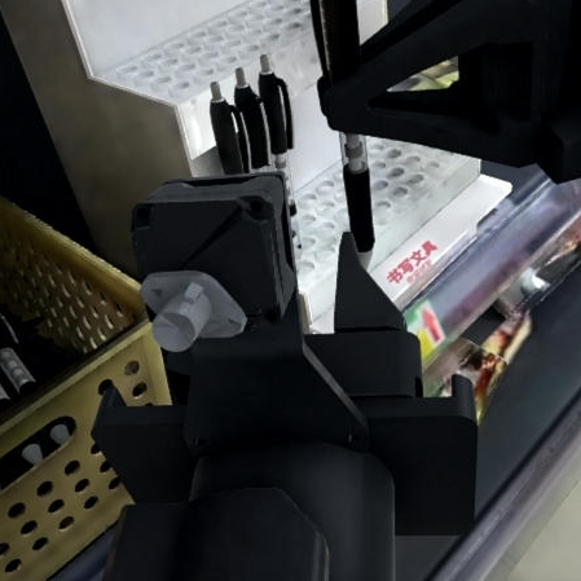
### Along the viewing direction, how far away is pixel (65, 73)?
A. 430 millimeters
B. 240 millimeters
A

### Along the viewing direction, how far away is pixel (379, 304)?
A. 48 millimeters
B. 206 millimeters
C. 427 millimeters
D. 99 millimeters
B

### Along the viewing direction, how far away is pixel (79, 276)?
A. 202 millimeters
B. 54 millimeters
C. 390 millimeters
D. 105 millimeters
C

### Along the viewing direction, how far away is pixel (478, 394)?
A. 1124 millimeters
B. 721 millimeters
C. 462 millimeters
B

